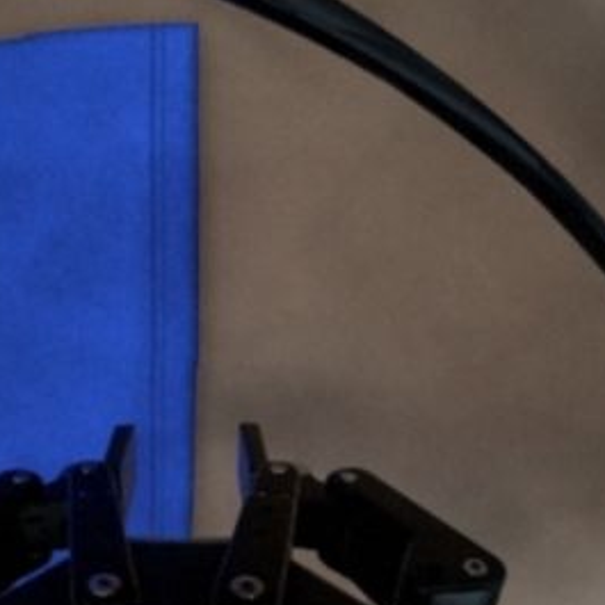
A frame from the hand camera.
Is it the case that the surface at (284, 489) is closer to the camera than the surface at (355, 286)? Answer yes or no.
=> yes
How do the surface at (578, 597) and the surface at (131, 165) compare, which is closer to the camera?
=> The surface at (131, 165).
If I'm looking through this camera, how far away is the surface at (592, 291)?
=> Roughly 26.4 cm from the viewpoint.
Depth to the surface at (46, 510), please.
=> Depth: 11.7 cm.
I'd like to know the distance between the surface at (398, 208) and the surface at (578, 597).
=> That's roughly 29.5 cm.
